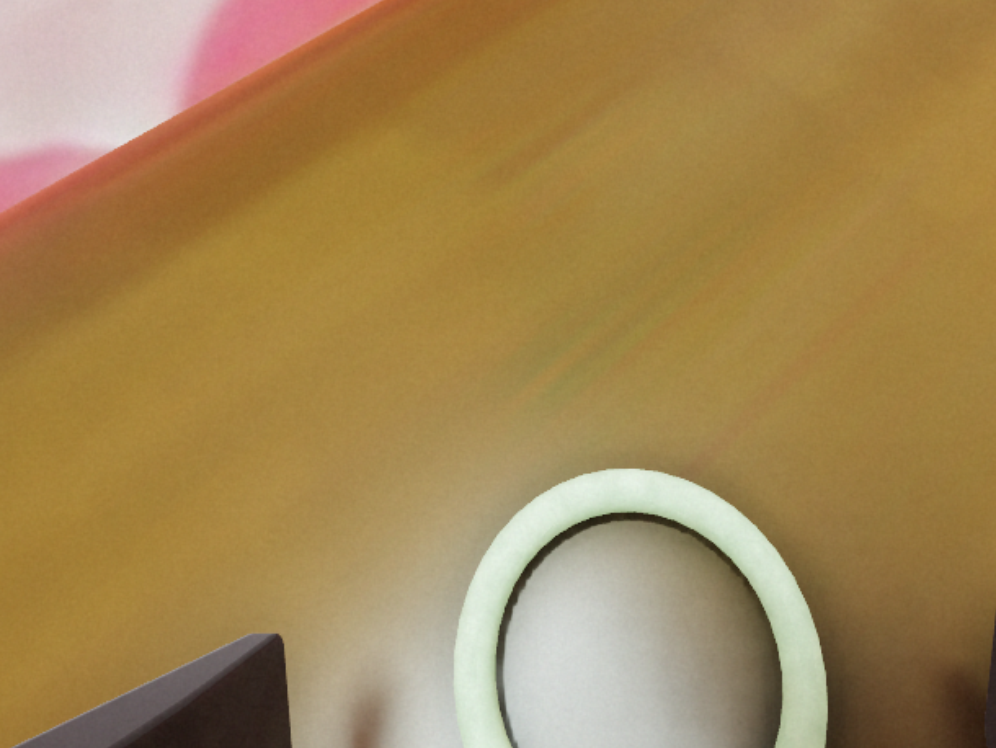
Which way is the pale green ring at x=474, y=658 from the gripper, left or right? Left, that's it.
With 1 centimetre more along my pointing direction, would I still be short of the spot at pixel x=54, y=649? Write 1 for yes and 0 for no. 1
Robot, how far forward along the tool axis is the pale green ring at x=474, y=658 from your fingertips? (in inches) Around 0.6 inches to go.
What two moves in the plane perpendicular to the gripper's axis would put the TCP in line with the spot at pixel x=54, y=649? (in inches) Go 2.7 inches left and 0.5 inches down.
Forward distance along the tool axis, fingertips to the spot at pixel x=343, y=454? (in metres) About 0.039 metres.
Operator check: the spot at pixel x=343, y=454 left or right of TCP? left
